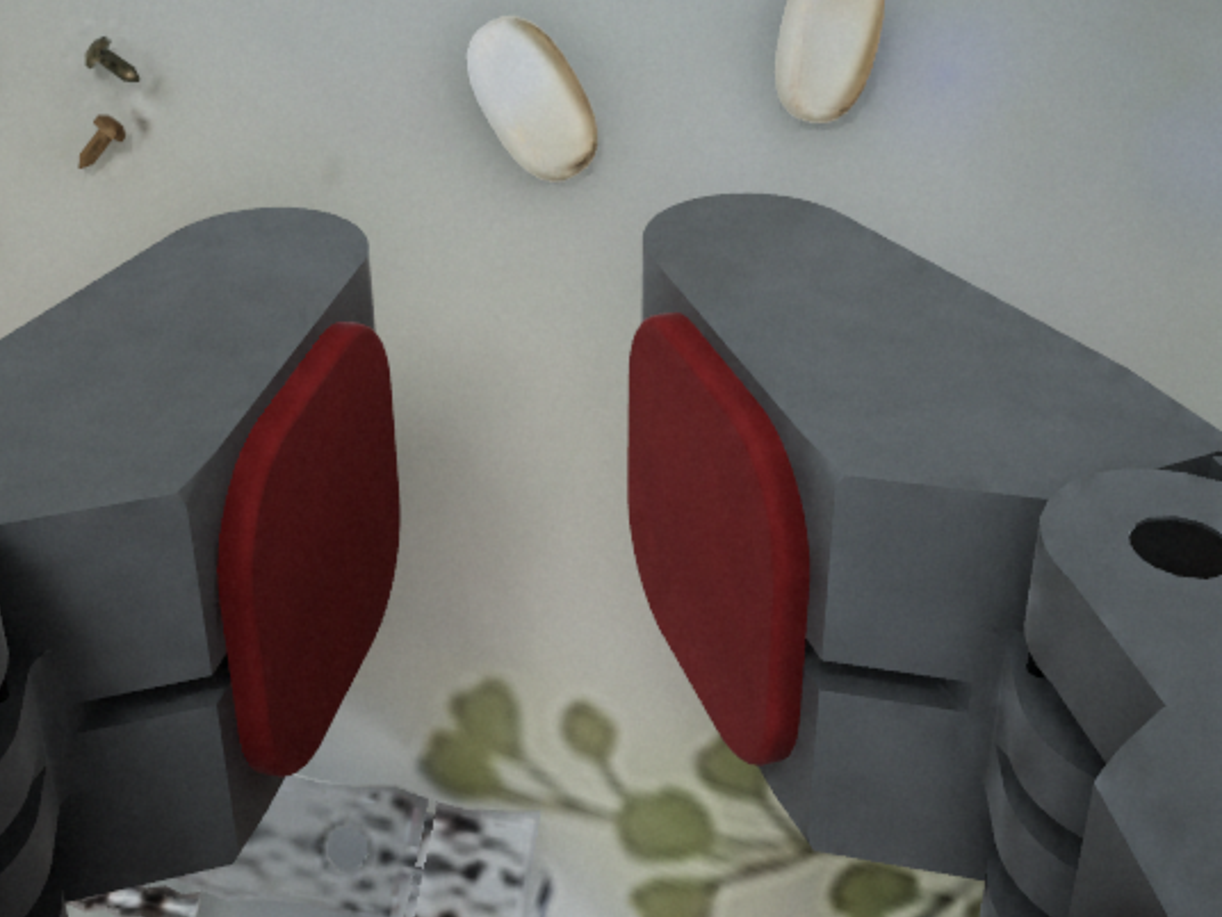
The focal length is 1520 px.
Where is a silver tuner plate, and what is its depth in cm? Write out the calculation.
Position in the image: (486, 902)
Endpoints: (342, 914), (366, 784)
Size in pixels = √((366 - 342)² + (914 - 784)²) = 132 px
Real size ≈ 1.5 cm
Distance from the camera = focal length × real size / size in pixels = 1520 × 1.5 / 132 = 17.3 cm
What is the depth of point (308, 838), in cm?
17.5
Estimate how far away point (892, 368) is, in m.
0.111
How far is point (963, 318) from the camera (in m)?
0.117
